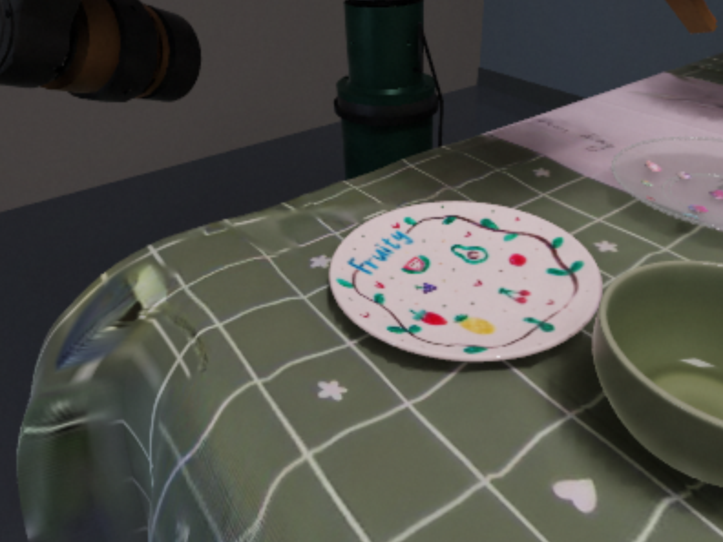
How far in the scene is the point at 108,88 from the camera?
0.355 metres

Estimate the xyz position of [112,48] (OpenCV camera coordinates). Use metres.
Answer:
(-0.151, -0.137, 0.339)

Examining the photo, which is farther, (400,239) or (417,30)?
(417,30)

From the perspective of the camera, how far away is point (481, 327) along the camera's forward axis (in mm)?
264

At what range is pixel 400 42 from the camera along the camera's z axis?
0.665 m

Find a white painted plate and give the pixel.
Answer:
(477, 260)

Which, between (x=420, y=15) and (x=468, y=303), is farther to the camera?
(x=420, y=15)

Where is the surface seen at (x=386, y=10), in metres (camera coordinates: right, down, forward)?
(0.031, -0.310, 0.640)

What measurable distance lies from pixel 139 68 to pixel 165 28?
0.041m

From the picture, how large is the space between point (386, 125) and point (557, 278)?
1.505 ft

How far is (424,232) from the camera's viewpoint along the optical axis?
13.19 inches

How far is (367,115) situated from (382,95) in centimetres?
3.1

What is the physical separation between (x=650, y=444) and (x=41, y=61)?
345mm

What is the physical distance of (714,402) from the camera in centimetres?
21.9

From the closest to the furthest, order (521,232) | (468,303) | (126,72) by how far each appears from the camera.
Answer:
(468,303) → (521,232) → (126,72)

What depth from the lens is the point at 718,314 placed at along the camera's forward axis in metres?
0.230

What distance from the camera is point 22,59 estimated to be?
0.976ft

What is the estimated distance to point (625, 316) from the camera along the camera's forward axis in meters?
0.229
